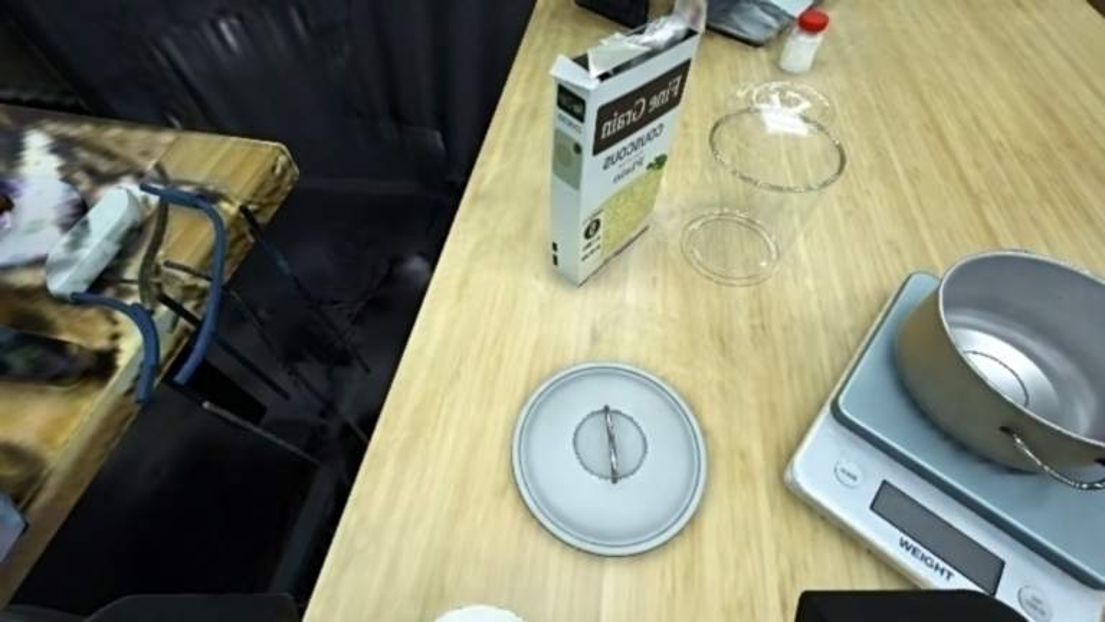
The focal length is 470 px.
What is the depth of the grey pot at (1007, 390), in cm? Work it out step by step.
True span ~ 12.3 cm
Opposite edges: (999, 250), (999, 462)
Apparent span = 462 - 250 = 212 px
Depth = focal length * true span / apparent span = 470 * 12.3 / 212 = 27.3 cm
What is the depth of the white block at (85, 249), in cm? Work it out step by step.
True span ~ 12.8 cm
Opposite edges: (50, 292), (133, 193)
Apparent span = sqrt((133 - 50)**2 + (292 - 193)**2) = 129 px
Depth = focal length * true span / apparent span = 470 * 12.8 / 129 = 46.6 cm
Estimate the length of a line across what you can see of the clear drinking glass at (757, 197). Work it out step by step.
True span ~ 8.3 cm
Opposite edges: (702, 160), (803, 228)
Apparent span = sqrt((803 - 702)**2 + (228 - 160)**2) = 122 px
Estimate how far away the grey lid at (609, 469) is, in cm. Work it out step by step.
True span ~ 12.0 cm
Opposite edges: (609, 361), (609, 557)
Apparent span = 557 - 361 = 196 px
Depth = focal length * true span / apparent span = 470 * 12.0 / 196 = 28.8 cm
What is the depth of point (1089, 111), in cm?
50.6
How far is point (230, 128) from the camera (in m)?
1.459
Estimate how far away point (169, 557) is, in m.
0.965
